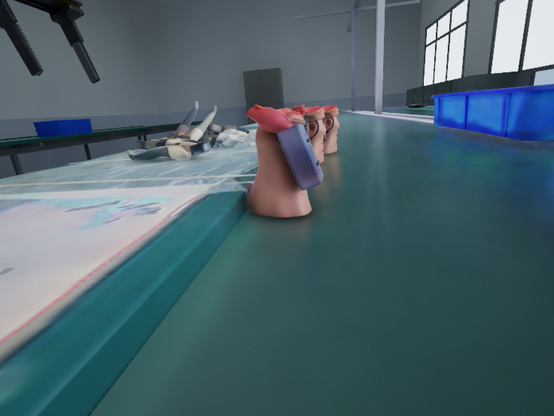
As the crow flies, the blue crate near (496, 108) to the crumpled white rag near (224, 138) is 47 cm.
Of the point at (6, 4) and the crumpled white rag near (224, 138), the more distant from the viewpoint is the crumpled white rag near (224, 138).
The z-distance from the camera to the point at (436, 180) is 30 cm.
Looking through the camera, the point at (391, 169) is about 37 cm away.
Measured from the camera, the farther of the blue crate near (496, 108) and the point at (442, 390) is the blue crate near (496, 108).
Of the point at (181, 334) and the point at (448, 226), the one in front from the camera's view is the point at (181, 334).
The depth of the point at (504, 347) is 10 cm.
